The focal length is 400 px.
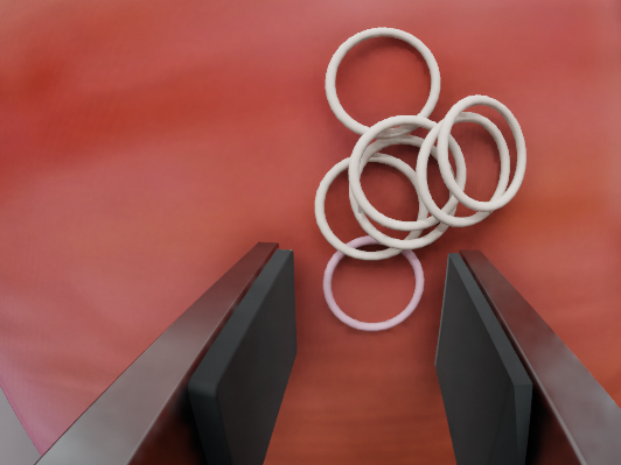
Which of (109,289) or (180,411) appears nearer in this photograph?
(180,411)

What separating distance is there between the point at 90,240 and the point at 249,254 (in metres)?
0.047

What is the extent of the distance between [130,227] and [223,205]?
0.080 ft

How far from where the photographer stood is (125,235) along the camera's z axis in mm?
86

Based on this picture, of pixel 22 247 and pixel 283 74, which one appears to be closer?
pixel 283 74

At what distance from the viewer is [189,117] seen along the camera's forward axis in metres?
0.076

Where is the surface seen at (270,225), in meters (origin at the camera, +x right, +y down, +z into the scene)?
(-0.008, -0.001, 0.079)

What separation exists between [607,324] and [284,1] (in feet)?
0.328

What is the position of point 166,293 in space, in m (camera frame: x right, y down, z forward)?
(-0.033, 0.014, 0.088)

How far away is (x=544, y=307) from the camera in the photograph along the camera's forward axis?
76mm

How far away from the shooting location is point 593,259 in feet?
0.232

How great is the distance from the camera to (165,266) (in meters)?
0.086

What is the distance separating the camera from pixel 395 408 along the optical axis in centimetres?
8.8

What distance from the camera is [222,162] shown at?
0.253ft

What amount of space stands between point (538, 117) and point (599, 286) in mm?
41

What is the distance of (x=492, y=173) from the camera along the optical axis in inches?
2.75

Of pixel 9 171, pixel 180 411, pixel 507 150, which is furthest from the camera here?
pixel 9 171
